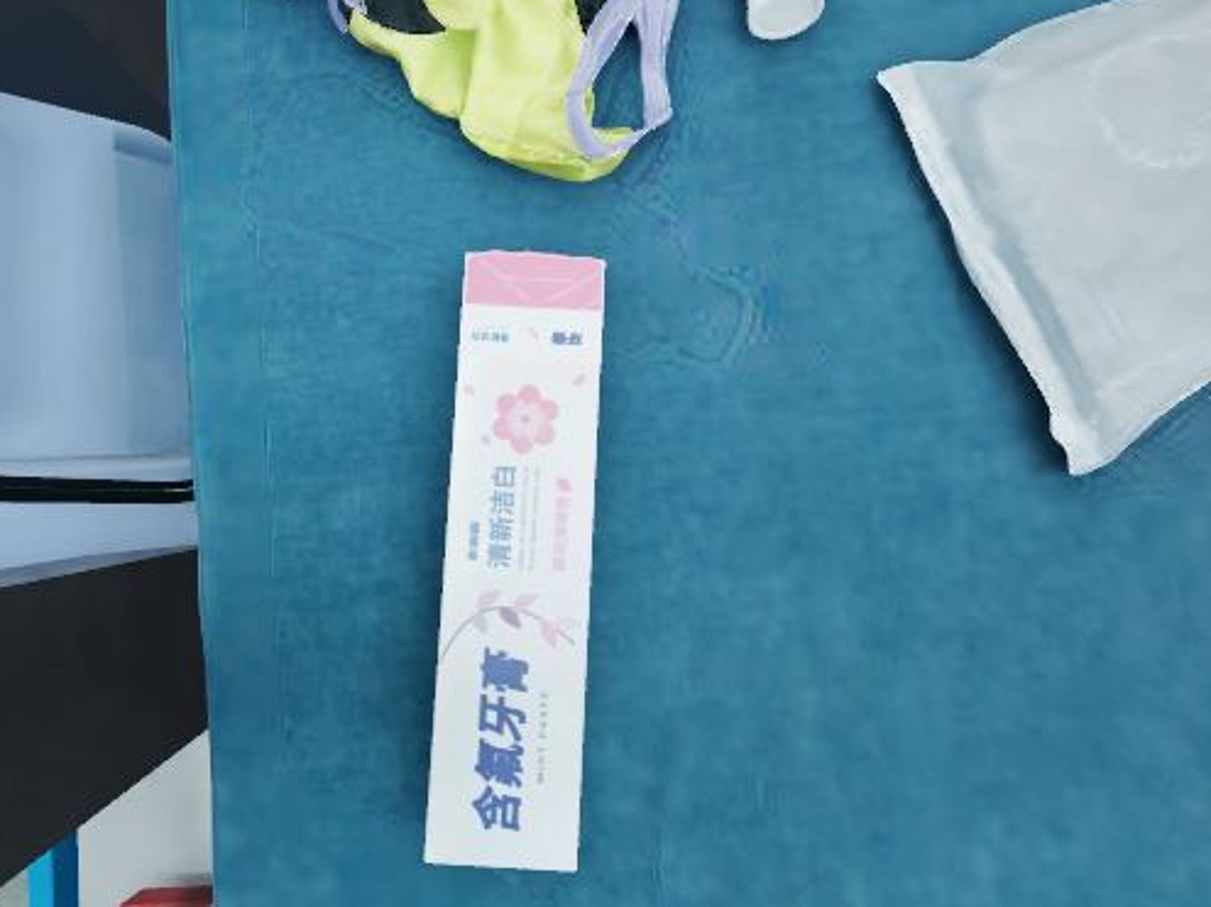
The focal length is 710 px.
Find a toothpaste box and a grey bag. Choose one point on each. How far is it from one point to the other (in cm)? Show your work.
Toothpaste box: pixel (514, 558), depth ≈ 27.0 cm
Grey bag: pixel (1129, 279), depth ≈ 29.3 cm
Gap across the image ≈ 27.4 cm
Depth gap = 29.3 − 27.0 = 2.3 cm
Distance = √(gap across the image² + depth gap²) = √(27.4² + 2.3²) = 27.5 cm
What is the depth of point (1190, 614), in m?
0.31
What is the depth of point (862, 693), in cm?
30.4
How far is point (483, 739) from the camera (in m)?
0.26
